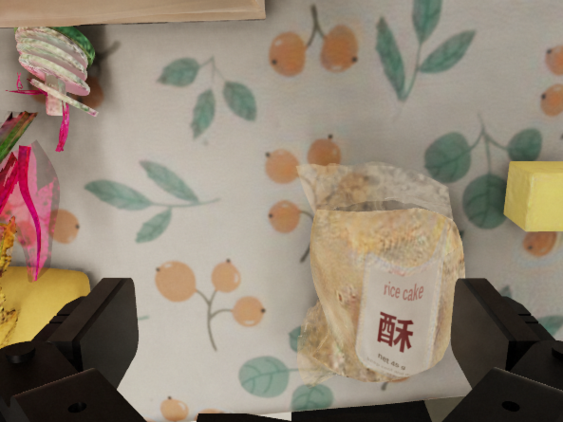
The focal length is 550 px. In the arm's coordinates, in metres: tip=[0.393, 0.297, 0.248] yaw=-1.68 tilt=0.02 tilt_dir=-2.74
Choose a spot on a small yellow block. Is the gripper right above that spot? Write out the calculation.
Small yellow block: at (557, 192)
Where the gripper would land: (291, 167)
Error right in the picture ≈ 0.147 m
Error up in the picture ≈ -0.006 m
Picture right, in the arm's axes = (cos(yaw), sin(yaw)) = (cos(-1.68), sin(-1.68)) = (-0.109, -0.994)
Picture up, in the arm's axes = (-sin(yaw), cos(yaw)) = (0.994, -0.109)
Move = error right × picture right + error up × picture up = 0.147 × (-0.109, -0.994) + (-0.006) × (0.994, -0.109) = (-0.022, -0.145) m
Goal = tip + move = (0.393, 0.297) + (-0.022, -0.145) = (0.371, 0.152) m
Length of the move = √((-0.022)² + (-0.145)²) = 0.147 m
Lined up (within 0.02 m)? 0.147 ≥ 0.02, so no
